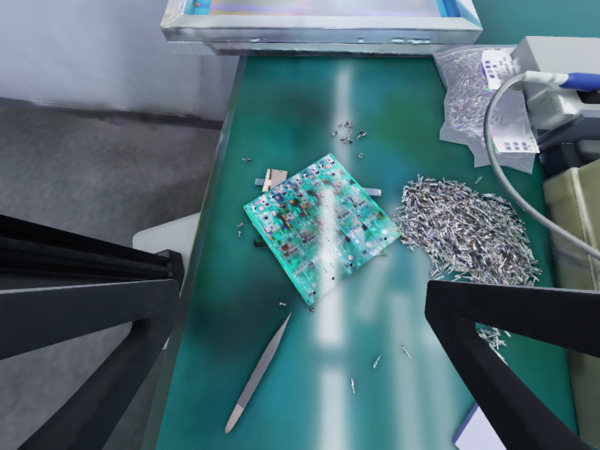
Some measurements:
1. What's the spatial distance between the green circuit board at x=312, y=244 and the flat plate at x=272, y=174? Tell me briefly.
About 11.2 centimeters apart.
2. which one closer to camera, the flat plate at x=272, y=174 or the tweezers at x=251, y=383? Tell me briefly.
Should be the tweezers.
3. Depth reading at the point at x=320, y=290? Tell me briefly.
23.7 centimeters or so.
4. What's the distance from my viewpoint to the green circuit board at x=312, y=244? Tell me briefly.
Its depth is about 25.4 centimeters.
5. How far does the grey cable at x=516, y=197 lie from the point of view of this shot? Tell me briefly.
Close to 23.4 centimeters.
